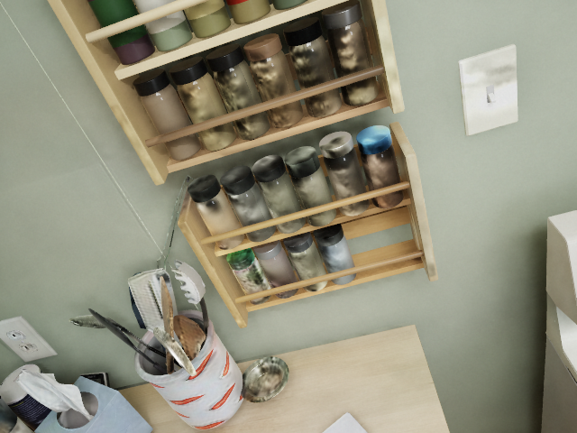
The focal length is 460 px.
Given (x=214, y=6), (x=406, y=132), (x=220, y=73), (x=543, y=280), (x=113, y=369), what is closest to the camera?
(x=214, y=6)

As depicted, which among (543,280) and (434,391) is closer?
(434,391)

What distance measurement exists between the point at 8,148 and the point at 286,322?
0.545 m

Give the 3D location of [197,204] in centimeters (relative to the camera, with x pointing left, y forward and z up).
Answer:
(12.6, 64.0, 1.7)

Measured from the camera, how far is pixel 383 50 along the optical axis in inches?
19.44

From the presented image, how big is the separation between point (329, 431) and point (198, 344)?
10.22 inches

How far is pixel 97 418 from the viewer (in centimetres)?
77.3

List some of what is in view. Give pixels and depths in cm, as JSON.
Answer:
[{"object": "wooden spatula", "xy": [169, 321], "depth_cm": 69.6}, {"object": "small dish", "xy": [257, 377], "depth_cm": 88.8}, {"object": "spice jar", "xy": [279, 74], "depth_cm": 53.8}]

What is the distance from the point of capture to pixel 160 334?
0.639m

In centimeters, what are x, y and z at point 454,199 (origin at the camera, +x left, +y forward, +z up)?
(-26.3, 72.7, 2.6)

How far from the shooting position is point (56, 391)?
76.9 centimetres

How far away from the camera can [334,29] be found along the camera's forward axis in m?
0.514

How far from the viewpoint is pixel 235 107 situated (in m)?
0.557

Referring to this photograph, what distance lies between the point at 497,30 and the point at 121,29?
0.448 meters

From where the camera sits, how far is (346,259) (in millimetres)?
708

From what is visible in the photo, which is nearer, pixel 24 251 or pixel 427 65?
pixel 427 65

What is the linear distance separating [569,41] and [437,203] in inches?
10.86

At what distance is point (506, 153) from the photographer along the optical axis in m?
0.680
